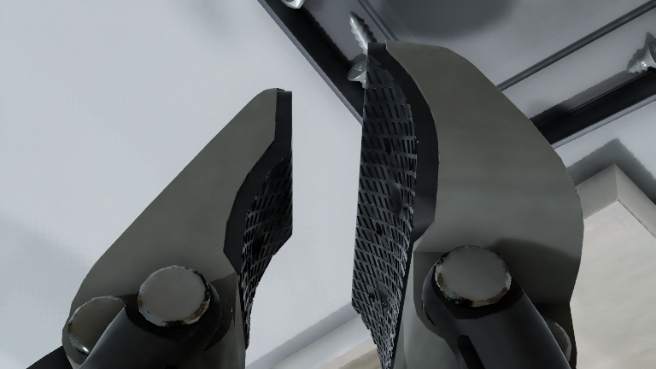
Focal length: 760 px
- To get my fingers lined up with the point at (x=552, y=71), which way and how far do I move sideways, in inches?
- 1.9 in right
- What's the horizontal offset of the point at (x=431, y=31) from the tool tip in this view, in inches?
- 0.9 in right
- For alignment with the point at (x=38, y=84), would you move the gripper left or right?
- Left
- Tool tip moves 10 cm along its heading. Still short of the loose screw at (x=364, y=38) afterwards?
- No
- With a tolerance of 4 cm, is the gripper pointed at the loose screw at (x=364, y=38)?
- Yes
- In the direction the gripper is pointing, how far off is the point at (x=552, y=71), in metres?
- 0.034 m
